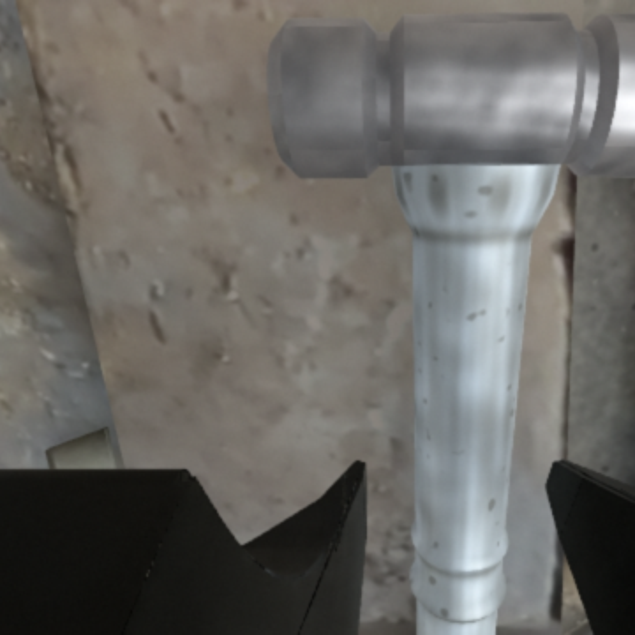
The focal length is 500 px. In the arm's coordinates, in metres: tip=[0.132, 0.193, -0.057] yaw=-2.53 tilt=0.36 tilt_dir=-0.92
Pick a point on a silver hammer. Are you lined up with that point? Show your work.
Silver hammer: at (350, 106)
Going straight down, the gripper lands at: (455, 438)
Offset right in the image ≈ -0.027 m
Offset up in the image ≈ 0.082 m
Image right, in the arm's axes = (cos(yaw), sin(yaw)) = (cos(-2.53), sin(-2.53)) = (-0.819, -0.574)
Image up, in the arm's axes = (-sin(yaw), cos(yaw)) = (0.574, -0.819)
Move = offset right × image right + offset up × image up = -0.027 × (-0.819, -0.574) + 0.082 × (0.574, -0.819) = (0.069, -0.052) m
Target = tip + move = (0.132, 0.193) + (0.069, -0.052) = (0.201, 0.141) m
Distance to move = √(0.069² + (-0.052)²) = 0.086 m
Lined up (within 0.02 m)? 0.086 ≥ 0.02, so no
